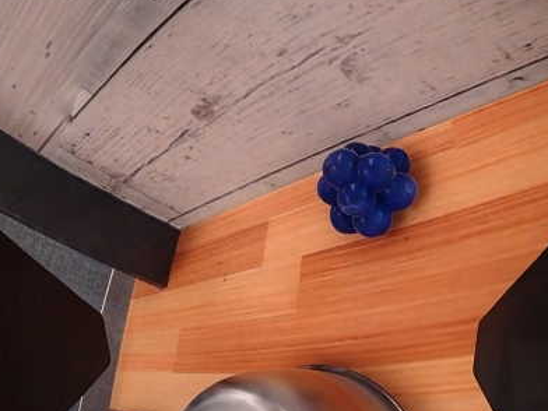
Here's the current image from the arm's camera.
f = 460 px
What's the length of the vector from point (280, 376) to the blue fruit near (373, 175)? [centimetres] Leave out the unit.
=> 8.8
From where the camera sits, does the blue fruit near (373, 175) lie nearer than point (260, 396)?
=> No.
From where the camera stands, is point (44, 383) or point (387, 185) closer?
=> point (44, 383)
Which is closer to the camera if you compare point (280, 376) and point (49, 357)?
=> point (49, 357)
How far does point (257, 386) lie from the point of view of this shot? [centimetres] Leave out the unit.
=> 15.4
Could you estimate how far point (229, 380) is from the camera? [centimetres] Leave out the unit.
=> 16.6
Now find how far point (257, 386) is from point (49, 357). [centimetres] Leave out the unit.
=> 9.7
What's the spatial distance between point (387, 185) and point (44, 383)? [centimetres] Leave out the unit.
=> 15.4
